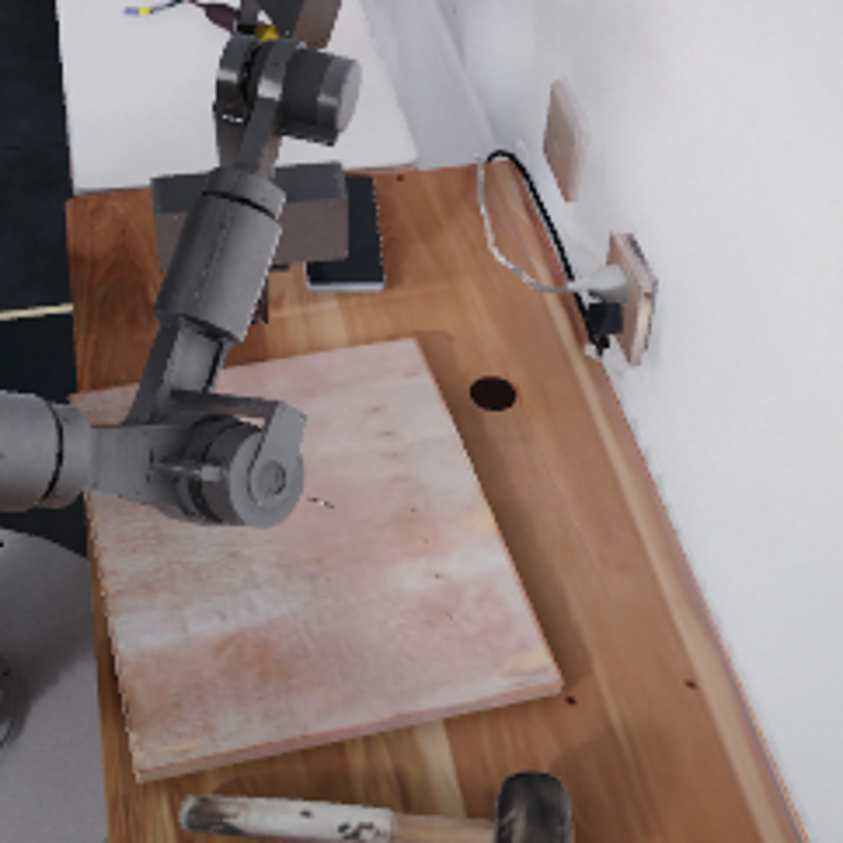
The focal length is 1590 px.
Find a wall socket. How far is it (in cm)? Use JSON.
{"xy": [635, 339], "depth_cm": 137.2}
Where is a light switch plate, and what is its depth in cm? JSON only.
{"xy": [562, 141], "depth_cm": 155.1}
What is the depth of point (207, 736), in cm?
117.5
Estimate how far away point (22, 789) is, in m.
1.66
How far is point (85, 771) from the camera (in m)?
1.67
